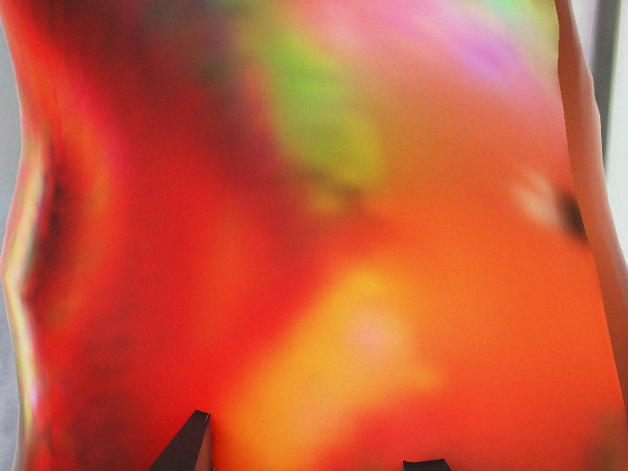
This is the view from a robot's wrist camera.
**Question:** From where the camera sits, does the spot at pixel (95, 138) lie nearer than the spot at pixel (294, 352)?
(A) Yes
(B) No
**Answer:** B

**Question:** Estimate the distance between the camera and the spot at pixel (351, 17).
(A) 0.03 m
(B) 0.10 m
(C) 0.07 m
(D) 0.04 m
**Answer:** B

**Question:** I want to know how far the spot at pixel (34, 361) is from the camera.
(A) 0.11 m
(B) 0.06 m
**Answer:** A

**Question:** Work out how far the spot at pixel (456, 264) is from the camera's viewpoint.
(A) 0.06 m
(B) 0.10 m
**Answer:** B

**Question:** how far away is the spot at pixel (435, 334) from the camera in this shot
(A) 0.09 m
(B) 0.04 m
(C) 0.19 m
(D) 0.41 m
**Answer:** A

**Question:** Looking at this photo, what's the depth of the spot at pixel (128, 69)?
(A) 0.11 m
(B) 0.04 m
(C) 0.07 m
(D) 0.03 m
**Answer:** A

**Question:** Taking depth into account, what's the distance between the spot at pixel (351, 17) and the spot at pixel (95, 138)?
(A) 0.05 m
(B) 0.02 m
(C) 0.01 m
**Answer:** A

